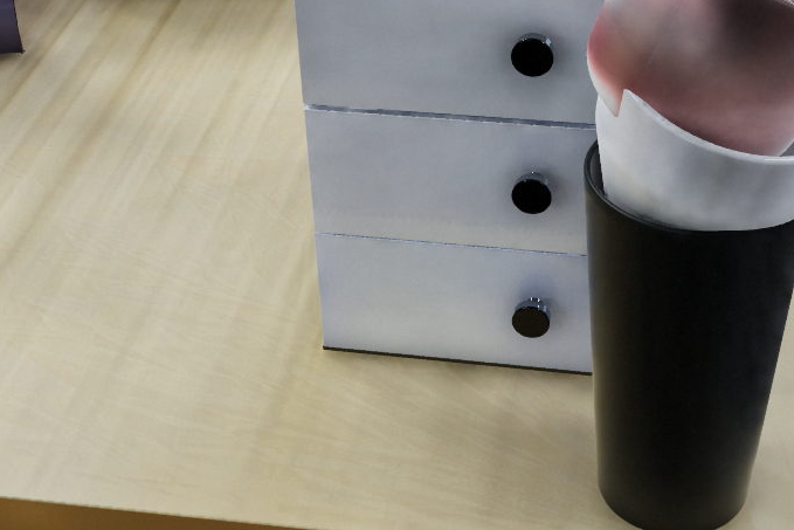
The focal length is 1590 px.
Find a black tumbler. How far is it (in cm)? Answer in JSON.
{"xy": [684, 365], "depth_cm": 47.7}
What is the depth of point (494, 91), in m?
0.533
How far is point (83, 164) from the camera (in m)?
0.730
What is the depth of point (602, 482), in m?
0.533
